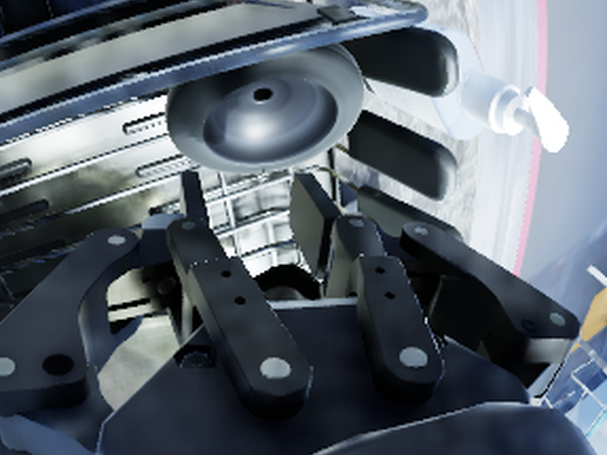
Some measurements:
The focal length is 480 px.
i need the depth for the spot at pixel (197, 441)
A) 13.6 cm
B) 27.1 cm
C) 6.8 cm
C) 6.8 cm

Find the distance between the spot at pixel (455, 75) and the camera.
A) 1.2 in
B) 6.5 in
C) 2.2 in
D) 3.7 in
B) 6.5 in

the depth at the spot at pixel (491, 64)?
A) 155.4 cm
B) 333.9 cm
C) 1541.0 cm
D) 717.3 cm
A) 155.4 cm

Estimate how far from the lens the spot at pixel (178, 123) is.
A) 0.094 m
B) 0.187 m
B) 0.187 m

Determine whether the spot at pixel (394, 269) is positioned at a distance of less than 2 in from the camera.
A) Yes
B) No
B) No

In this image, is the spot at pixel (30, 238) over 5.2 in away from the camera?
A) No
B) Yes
B) Yes

